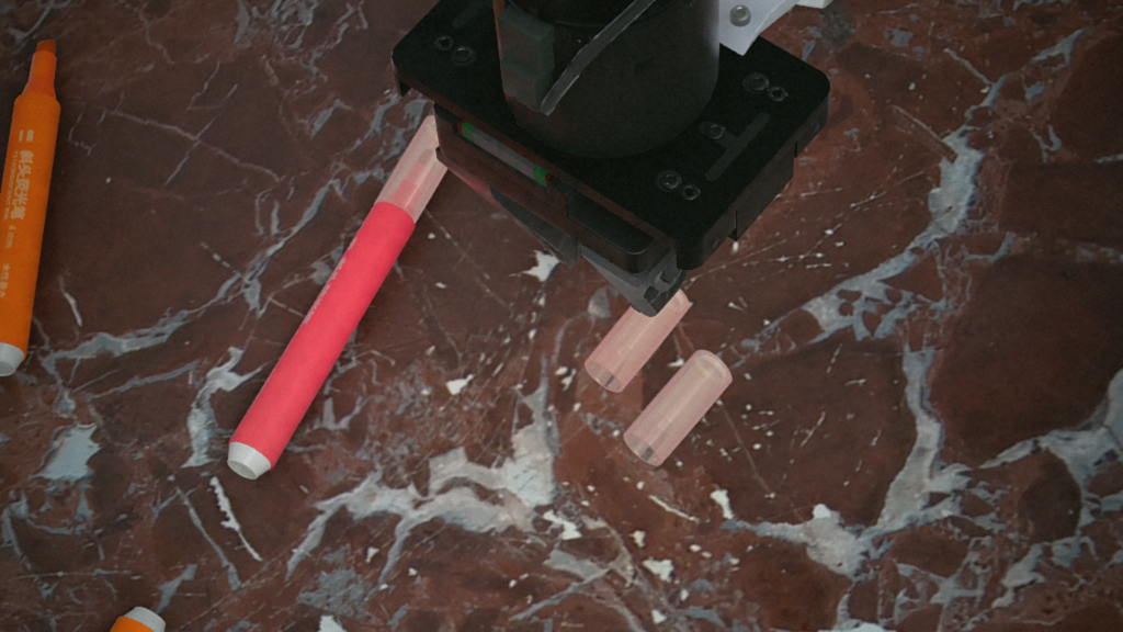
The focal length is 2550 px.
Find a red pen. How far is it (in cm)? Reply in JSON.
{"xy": [306, 381], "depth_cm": 76.8}
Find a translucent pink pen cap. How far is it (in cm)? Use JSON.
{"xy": [622, 346], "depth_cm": 76.8}
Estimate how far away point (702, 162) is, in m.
0.654
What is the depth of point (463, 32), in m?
0.680
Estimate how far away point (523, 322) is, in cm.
79.0
